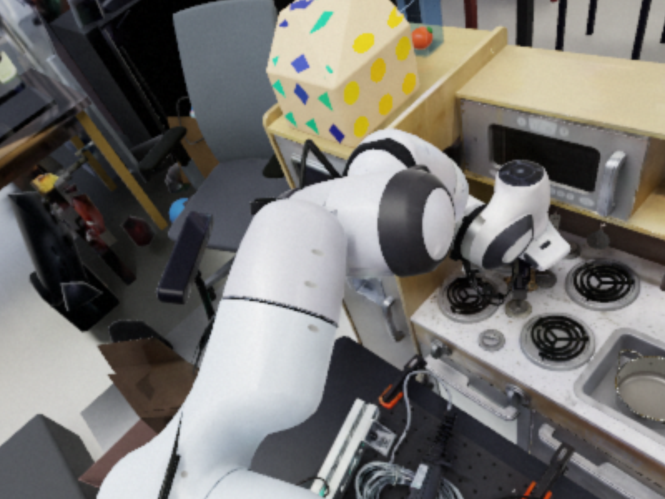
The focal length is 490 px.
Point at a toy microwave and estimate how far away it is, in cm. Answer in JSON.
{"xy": [581, 178], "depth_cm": 81.1}
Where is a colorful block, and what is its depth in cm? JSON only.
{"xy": [338, 92], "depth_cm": 74.1}
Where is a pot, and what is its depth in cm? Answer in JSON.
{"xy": [642, 390], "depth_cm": 93.5}
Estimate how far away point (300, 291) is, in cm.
40.2
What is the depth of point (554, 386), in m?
0.926
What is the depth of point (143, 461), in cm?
41.5
